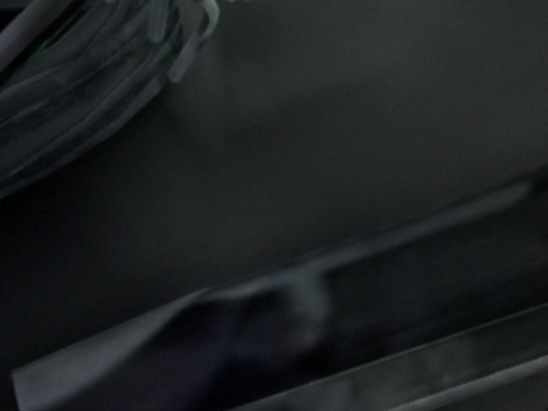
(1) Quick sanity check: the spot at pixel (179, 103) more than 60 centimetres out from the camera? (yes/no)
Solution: no
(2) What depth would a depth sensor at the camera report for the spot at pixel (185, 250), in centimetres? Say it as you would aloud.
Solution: thirty-one centimetres
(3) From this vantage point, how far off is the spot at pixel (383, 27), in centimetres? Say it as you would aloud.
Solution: thirty-three centimetres
